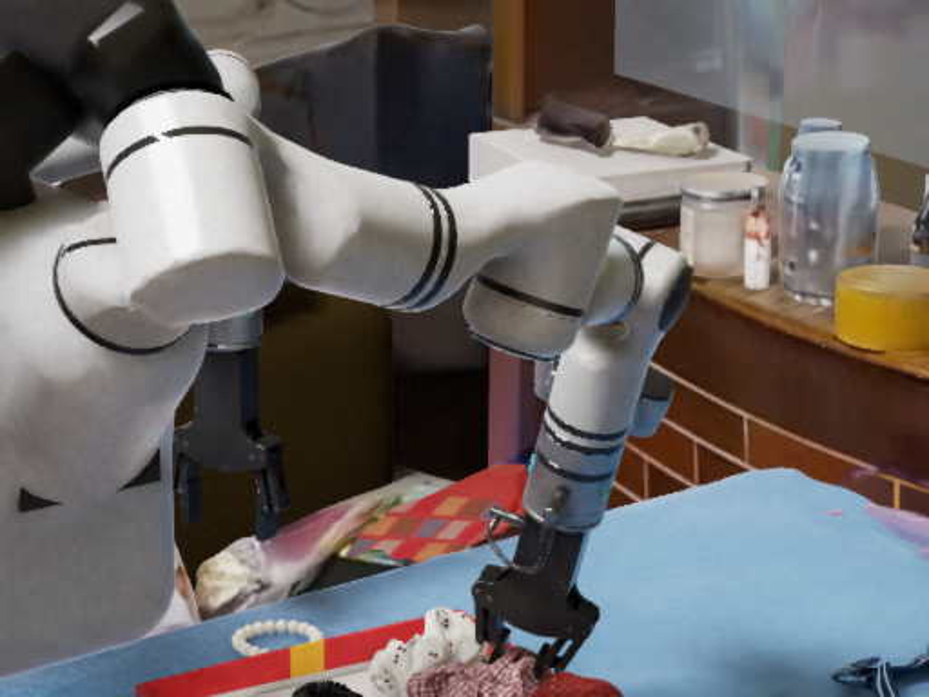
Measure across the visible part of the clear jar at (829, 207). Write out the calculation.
Physical size: about 16.5 cm
Endpoints: (829, 130), (829, 304)
Size in the image = 304 - 130 = 174 px
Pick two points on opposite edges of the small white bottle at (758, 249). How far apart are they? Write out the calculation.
Physical size: about 10.1 cm
Endpoints: (758, 183), (758, 288)
Size in the image = 288 - 183 = 105 px
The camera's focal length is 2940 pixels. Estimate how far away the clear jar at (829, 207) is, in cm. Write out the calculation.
Depth = focal length * physical size / size in the image = 2940 * 16.5 / 174 = 278.8 cm
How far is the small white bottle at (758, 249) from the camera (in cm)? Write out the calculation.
Depth = focal length * physical size / size in the image = 2940 * 10.1 / 105 = 282.8 cm
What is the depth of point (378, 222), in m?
1.575
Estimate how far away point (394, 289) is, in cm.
160.2
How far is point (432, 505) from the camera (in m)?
3.069
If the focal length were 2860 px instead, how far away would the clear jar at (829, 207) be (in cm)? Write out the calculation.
Depth = focal length * physical size / size in the image = 2860 * 16.5 / 174 = 271.2 cm
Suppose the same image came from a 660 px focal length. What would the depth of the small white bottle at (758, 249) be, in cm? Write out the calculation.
Depth = focal length * physical size / size in the image = 660 * 10.1 / 105 = 63.5 cm
